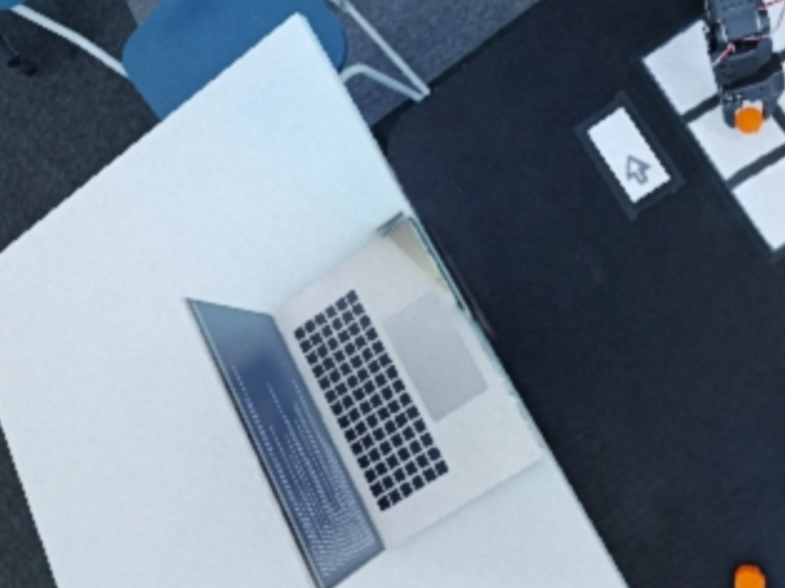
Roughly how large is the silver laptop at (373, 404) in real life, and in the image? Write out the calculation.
Actual size ~ 35.5 cm
Endpoints: (318, 280), (428, 525)
Apparent size = sqrt((428 - 318)**2 + (525 - 280)**2) = 269 px
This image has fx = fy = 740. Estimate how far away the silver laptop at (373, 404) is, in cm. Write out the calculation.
Distance from the camera = focal length * actual size / apparent size = 740 * 35.5 / 269 = 97.7 cm
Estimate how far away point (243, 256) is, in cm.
109.7
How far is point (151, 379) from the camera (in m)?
1.124
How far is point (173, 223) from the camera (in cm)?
114.6
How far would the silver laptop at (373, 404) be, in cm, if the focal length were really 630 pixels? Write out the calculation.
Distance from the camera = focal length * actual size / apparent size = 630 * 35.5 / 269 = 83.1 cm
